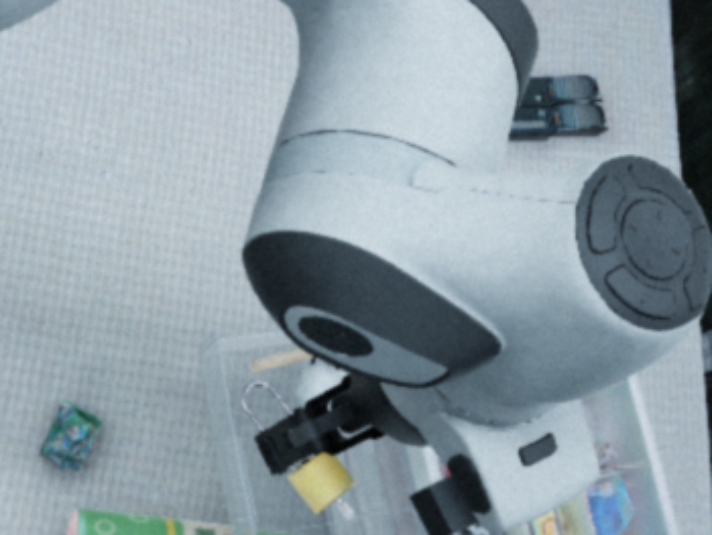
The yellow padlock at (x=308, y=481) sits 93.2 cm from the camera.
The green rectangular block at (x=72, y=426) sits 100.3 cm from the camera.
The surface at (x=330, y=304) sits 50.7 cm from the camera.
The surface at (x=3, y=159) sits 107.8 cm from the camera.
